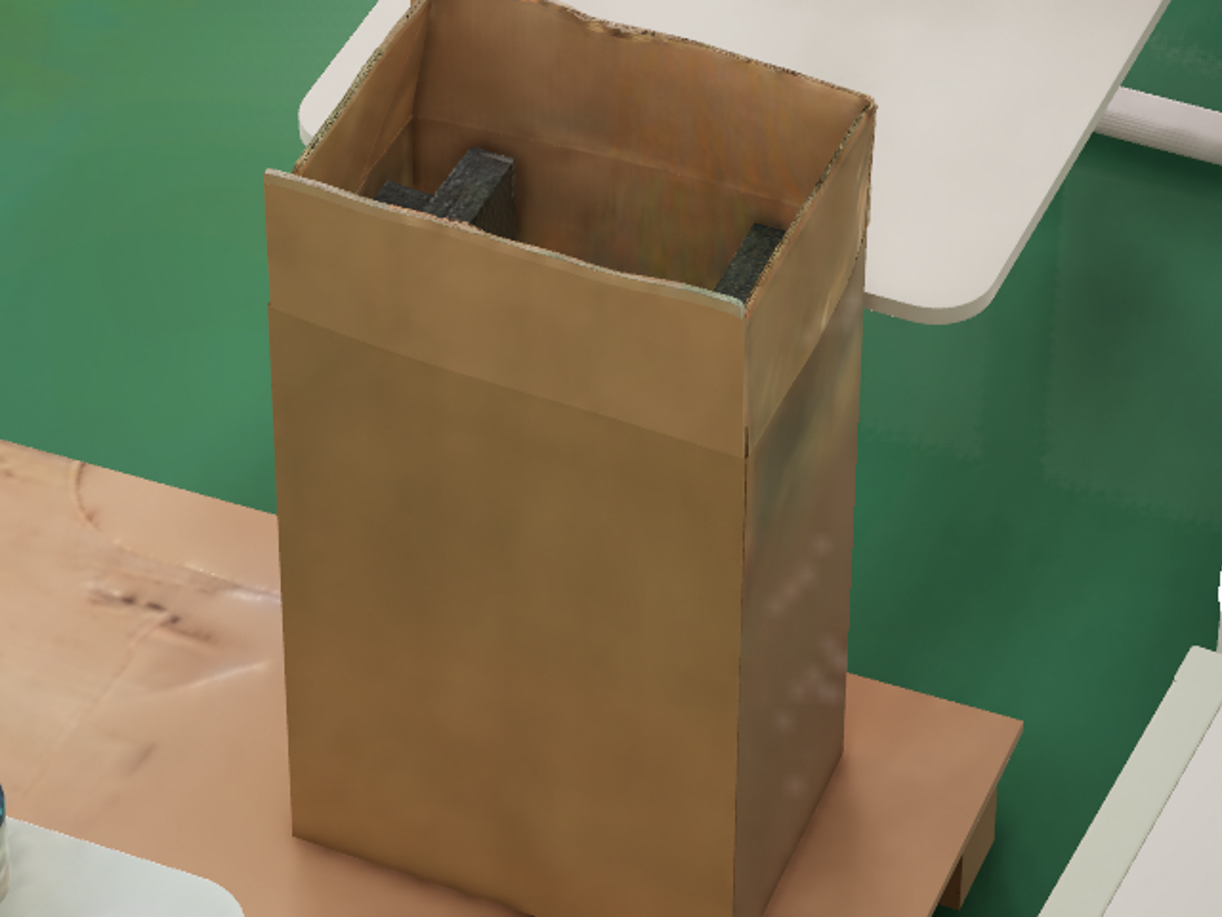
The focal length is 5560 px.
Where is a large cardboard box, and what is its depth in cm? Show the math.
Location: (535, 482)
Edge pixels: (275, 444), (854, 474)
Size in pixels = √((854 − 275)² + (474 − 444)²) = 580 px
True size ≈ 46.3 cm
Depth = focal length × true size / size in pixels = 5560 × 46.3 / 580 = 443.8 cm
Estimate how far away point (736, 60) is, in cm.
424.0
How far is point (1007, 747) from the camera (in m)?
4.675
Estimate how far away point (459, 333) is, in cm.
414.3
